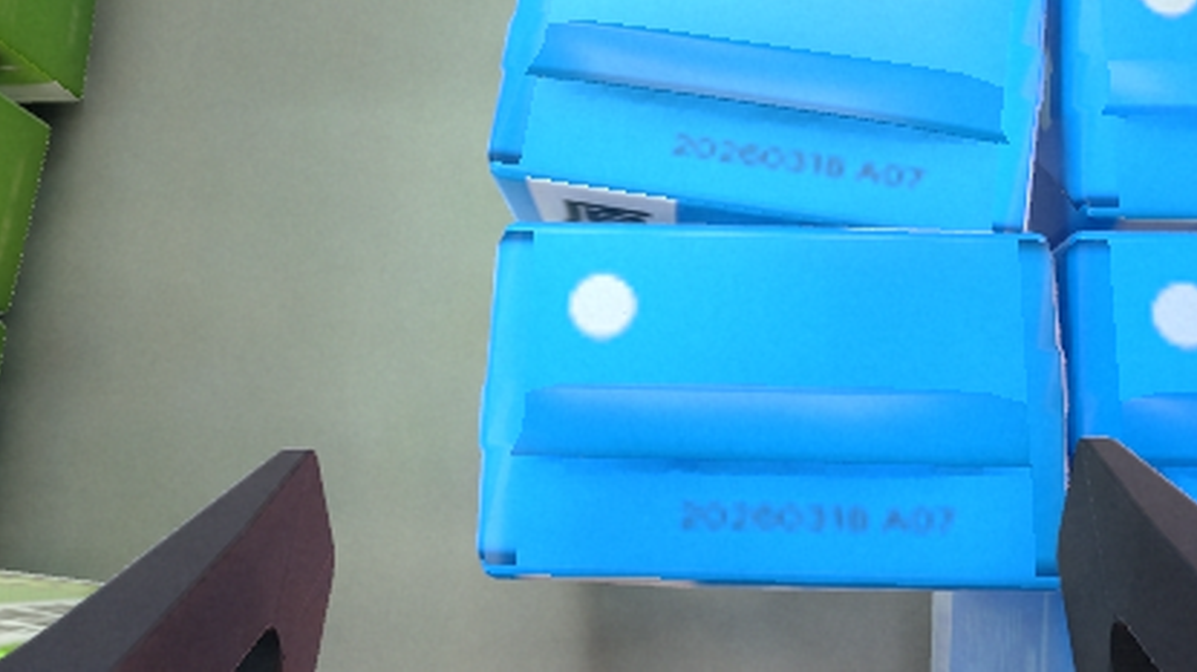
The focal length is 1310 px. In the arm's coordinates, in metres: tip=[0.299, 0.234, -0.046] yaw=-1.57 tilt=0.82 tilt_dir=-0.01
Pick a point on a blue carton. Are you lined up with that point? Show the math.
Blue carton: at (809, 416)
Where the gripper would land if it went straight down: (692, 509)
Error right in the picture: about 0.012 m
Error up in the picture: about 0.010 m
Picture right, in the arm's axes = (cos(yaw), sin(yaw)) = (cos(-1.57), sin(-1.57)) = (0.001, -1.000)
Picture up, in the arm's axes = (-sin(yaw), cos(yaw)) = (1.000, 0.001)
Move = error right * picture right + error up * picture up = 0.012 * (0.001, -1.000) + 0.010 * (1.000, 0.001) = (0.010, -0.012) m
Target = tip + move = (0.299, 0.234) + (0.010, -0.012) = (0.309, 0.222) m
Distance to move = sqrt(0.010^2 + (-0.012)^2) = 0.016 m
Lined up (within 0.02 m)? 0.016 < 0.02, so yes
